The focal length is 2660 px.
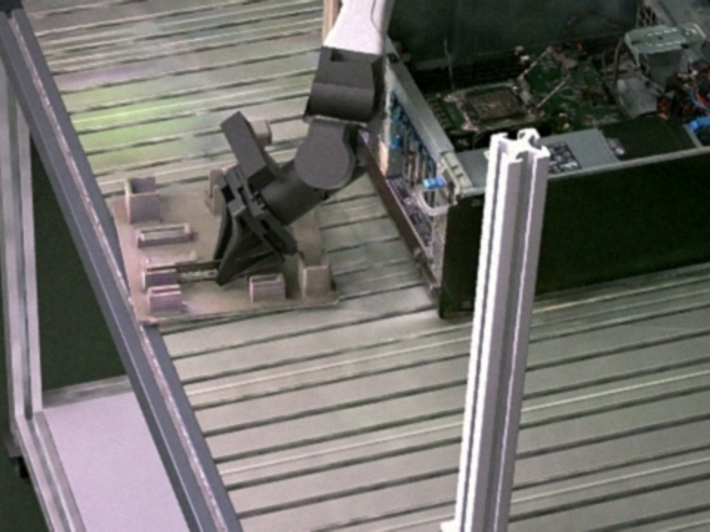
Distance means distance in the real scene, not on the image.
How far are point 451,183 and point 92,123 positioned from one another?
522 mm

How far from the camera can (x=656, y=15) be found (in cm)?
315.1

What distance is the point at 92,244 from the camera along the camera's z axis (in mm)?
2922

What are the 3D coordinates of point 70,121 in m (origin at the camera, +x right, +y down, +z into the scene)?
(-0.331, -0.168, 3.088)

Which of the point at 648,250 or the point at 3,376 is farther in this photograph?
the point at 3,376

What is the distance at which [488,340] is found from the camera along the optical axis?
7.775 ft

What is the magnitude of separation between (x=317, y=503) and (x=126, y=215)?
482 mm

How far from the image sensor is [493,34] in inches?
124.41

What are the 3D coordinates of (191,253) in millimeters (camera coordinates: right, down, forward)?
(-177, -14, 2883)

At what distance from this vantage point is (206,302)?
2.842 metres

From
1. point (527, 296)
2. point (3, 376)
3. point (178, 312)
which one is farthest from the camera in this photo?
point (3, 376)

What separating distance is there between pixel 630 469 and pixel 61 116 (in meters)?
0.833

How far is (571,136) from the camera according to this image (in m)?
2.830

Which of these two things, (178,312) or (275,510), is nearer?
(275,510)

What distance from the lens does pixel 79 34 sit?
3220mm

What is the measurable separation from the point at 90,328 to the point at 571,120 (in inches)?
47.94

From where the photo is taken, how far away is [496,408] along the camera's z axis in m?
2.429
